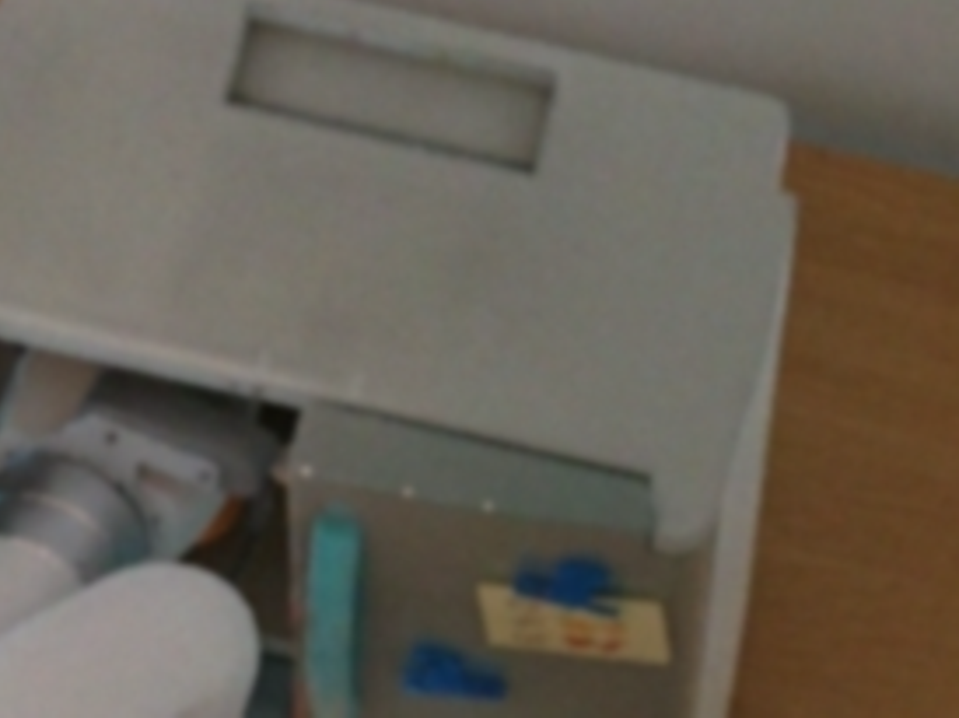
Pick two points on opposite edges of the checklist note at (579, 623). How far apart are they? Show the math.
Physical size ≈ 8.2 cm
Edge pixels: (483, 613), (664, 633)
Apparent size = √((664 - 483)² + (633 - 613)²) = 182 px
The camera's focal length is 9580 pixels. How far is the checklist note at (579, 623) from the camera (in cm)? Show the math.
Distance from the camera = focal length × physical size / apparent size = 9580 × 8.2 / 182 = 431.6 cm
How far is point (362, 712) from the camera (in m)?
4.50
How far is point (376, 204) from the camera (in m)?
4.26
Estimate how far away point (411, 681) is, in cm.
442.9
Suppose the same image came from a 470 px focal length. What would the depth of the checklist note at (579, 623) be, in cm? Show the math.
Distance from the camera = focal length × physical size / apparent size = 470 × 8.2 / 182 = 21.2 cm
